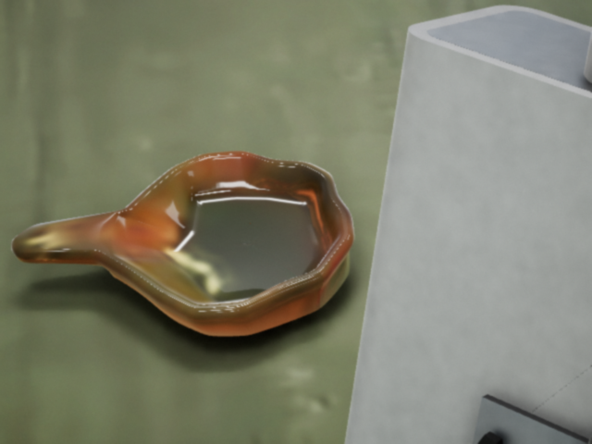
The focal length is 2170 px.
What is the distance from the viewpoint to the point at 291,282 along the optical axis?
0.640 metres

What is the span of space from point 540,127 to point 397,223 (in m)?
0.039

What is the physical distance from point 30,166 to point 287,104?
90 mm

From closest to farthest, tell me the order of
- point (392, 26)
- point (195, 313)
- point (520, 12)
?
point (520, 12) → point (195, 313) → point (392, 26)

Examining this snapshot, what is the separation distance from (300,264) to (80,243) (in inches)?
2.65

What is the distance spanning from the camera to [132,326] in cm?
66.2

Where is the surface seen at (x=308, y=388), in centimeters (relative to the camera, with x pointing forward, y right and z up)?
(63.4, 0.4, -4.9)

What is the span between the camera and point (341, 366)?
640 millimetres

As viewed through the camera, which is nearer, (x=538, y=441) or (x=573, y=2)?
(x=538, y=441)

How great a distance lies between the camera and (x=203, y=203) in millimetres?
686

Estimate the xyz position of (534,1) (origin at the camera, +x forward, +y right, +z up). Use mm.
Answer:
(785, 86, 80)

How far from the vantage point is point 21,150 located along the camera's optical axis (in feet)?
2.427

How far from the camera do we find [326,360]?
64.3 centimetres

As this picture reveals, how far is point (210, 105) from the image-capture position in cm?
75.1

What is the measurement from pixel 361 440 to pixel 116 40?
377 millimetres

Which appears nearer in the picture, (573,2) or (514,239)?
(514,239)

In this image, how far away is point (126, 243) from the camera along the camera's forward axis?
0.665 meters
